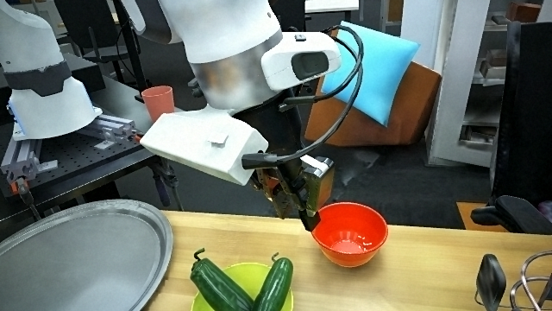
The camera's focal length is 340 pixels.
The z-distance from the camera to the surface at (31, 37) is 26.2 inches.
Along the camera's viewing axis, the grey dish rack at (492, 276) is 12.6 inches out.
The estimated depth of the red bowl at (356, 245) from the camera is 20.8 inches.
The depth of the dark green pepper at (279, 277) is 15.8 inches.
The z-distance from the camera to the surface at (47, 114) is 28.4 inches.
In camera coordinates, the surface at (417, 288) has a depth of 18.0 inches.
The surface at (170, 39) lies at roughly 12.5 inches from the camera.
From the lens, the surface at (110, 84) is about 51.3 inches away.
